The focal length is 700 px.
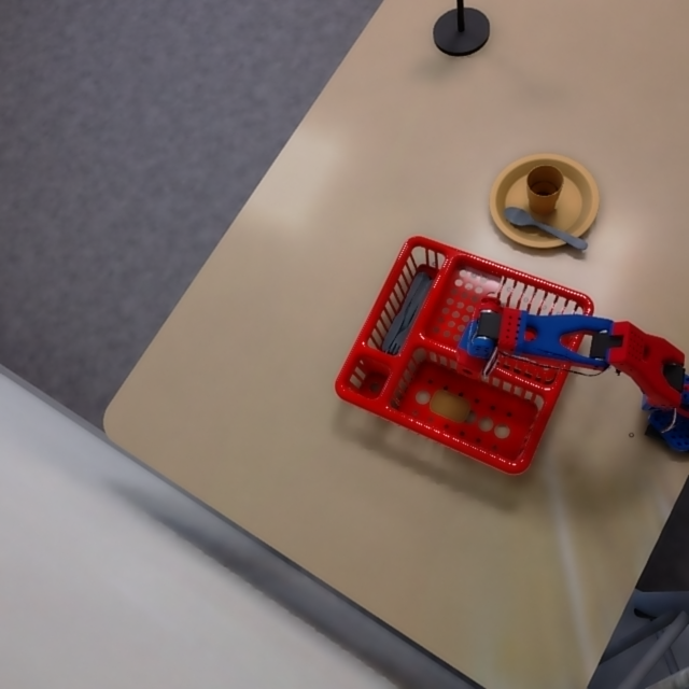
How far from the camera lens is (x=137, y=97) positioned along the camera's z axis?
231.9 cm

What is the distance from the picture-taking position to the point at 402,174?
117.7 centimetres

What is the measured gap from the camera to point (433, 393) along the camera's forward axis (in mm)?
1038

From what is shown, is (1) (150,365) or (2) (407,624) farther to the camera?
(1) (150,365)

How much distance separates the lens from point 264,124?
2.187 metres

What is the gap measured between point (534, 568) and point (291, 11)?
2011 mm

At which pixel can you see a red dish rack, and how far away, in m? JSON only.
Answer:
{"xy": [525, 409], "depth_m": 1.005}

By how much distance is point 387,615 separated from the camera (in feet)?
3.126

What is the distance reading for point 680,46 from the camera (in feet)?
3.806

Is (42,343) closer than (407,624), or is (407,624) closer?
(407,624)

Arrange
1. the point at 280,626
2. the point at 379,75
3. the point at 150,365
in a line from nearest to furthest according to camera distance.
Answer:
the point at 280,626 → the point at 150,365 → the point at 379,75

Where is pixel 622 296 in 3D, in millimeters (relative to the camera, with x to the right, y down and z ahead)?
(411, -71, 1039)

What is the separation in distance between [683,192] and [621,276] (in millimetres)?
169

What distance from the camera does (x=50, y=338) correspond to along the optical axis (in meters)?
2.071

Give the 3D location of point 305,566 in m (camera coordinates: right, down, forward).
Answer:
(-0.055, 0.314, 0.994)

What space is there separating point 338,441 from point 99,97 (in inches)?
71.44

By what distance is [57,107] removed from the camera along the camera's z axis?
2.369 m

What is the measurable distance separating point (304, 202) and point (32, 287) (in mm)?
1295

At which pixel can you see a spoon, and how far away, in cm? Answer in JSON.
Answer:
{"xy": [580, 244], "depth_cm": 105.7}
